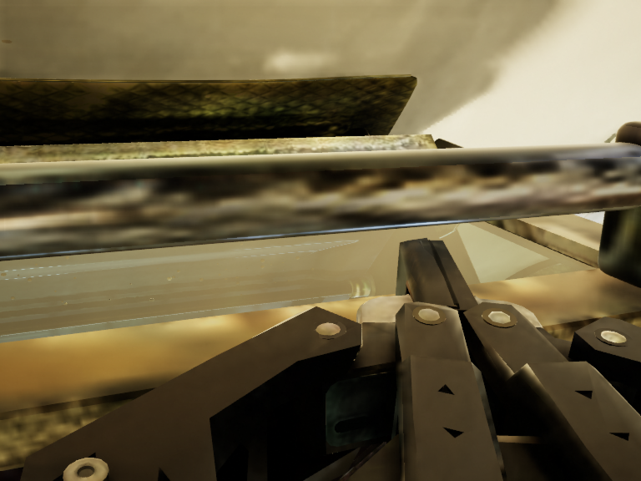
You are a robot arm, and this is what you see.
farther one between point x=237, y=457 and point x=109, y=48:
Point x=109, y=48
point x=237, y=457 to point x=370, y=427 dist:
0.027 metres
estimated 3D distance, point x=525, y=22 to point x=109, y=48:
0.217 metres
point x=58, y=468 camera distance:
0.085 metres
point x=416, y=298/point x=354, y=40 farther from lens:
Point x=354, y=40
